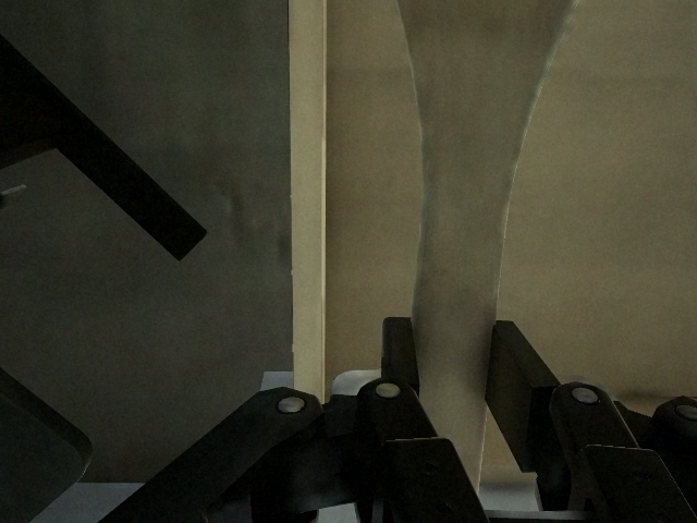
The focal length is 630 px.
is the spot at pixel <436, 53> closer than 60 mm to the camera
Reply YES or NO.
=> NO
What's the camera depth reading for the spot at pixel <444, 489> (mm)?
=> 90 mm
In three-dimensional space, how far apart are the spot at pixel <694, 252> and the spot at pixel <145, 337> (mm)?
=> 1054 mm
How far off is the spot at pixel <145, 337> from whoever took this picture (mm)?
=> 1229 mm
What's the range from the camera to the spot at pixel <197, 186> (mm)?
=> 1131 mm
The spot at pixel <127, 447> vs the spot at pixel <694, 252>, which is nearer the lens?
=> the spot at pixel <694, 252>
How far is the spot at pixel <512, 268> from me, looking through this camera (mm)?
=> 380 mm
